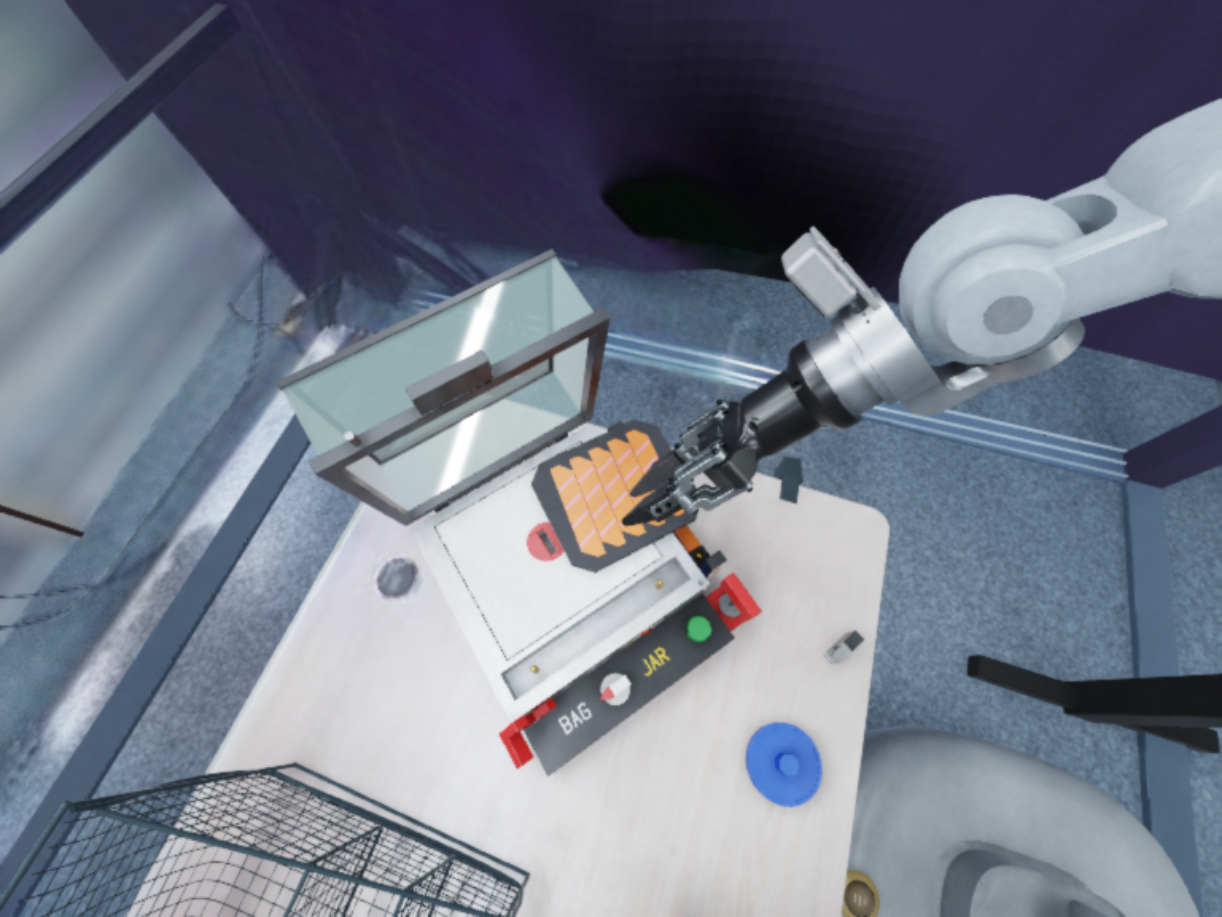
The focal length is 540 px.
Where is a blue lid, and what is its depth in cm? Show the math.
Pixel: (774, 749)
Opposite edges: (746, 764), (822, 764)
Apparent span = 822 - 746 = 76 px
True span ≈ 7.2 cm
Distance = focal length * true span / apparent span = 540 * 7.2 / 76 = 51.2 cm
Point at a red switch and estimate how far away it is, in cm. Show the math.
Pixel: (737, 594)
Opposite edges: (720, 582), (748, 620)
Apparent span = sqrt((748 - 720)^2 + (620 - 582)^2) = 47 px
True span ≈ 4.3 cm
Distance = focal length * true span / apparent span = 540 * 4.3 / 47 = 49.4 cm
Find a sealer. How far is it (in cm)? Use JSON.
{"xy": [467, 382], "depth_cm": 34.1}
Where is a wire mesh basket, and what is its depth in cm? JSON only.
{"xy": [424, 898], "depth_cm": 36.4}
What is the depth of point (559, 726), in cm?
50.2
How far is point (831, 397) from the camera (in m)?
0.349
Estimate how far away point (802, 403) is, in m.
0.366
